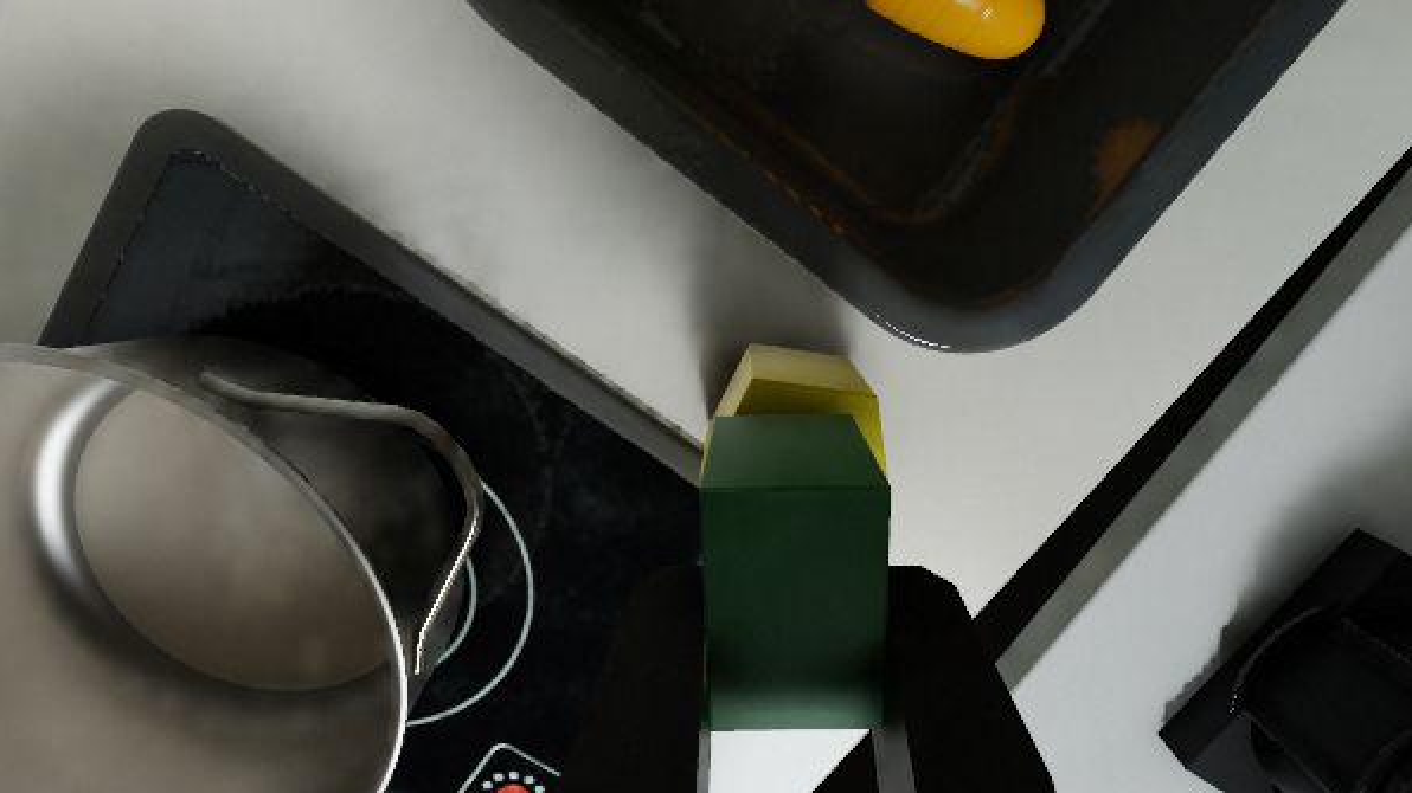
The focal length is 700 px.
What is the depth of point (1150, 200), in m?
0.162
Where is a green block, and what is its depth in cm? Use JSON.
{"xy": [778, 564], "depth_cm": 9.5}
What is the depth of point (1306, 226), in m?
0.169
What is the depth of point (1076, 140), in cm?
18.9
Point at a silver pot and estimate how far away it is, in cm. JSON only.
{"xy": [119, 661], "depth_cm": 18.6}
